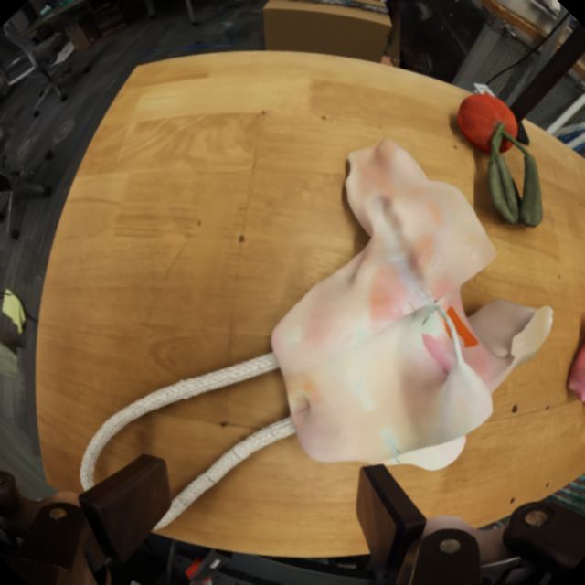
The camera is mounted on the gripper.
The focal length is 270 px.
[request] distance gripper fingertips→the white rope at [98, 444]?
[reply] 176 mm
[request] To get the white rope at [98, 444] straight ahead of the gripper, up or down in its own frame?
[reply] Down
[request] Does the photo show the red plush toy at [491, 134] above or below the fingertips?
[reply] Above
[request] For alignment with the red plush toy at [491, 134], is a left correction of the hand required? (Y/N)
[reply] N
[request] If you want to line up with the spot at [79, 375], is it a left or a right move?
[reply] Left
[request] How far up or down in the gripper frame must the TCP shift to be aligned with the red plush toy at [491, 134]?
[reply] Up 261 mm
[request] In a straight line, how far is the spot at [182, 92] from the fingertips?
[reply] 381 mm
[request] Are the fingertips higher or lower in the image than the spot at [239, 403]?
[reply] Lower
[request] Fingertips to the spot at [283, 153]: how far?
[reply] 256 mm
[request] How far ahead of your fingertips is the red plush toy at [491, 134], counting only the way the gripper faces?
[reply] 99 mm
